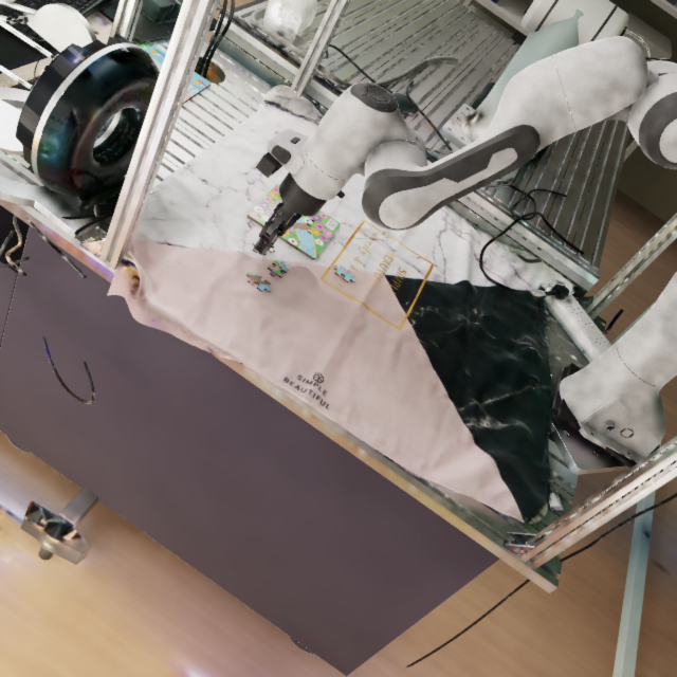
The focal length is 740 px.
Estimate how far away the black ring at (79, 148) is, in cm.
103.9
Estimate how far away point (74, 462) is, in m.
1.54
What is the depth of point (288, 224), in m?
1.21
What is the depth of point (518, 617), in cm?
201.8
